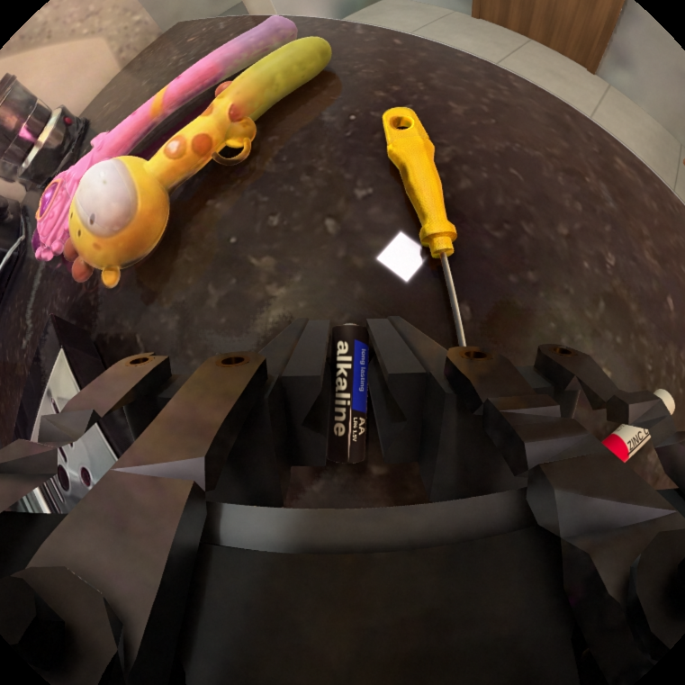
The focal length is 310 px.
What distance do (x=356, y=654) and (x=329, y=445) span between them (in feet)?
0.32

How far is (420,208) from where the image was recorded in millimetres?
113

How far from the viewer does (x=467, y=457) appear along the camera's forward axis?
0.161 ft

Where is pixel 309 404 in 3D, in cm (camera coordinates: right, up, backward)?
(-0.7, -1.2, -6.0)

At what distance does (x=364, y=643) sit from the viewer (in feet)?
0.04

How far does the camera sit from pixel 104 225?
11.0 cm

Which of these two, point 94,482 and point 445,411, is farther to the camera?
point 94,482

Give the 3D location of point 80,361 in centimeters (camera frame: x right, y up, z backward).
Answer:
(-14.0, -1.0, -12.4)

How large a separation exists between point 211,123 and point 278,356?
0.469 feet

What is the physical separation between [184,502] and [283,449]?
3.9 cm

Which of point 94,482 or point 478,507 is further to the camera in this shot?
point 94,482

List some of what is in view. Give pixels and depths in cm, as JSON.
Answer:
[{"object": "yellow screwdriver", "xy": [427, 204], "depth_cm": 11.1}, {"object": "yellow giraffe toy", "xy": [123, 230], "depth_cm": 11.7}]

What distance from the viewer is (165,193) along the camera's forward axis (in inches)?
5.21

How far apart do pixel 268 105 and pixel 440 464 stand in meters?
0.20

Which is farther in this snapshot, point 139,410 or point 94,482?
point 94,482

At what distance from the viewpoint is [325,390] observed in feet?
0.30

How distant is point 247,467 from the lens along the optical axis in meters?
0.05

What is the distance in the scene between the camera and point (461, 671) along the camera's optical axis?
0.009 meters
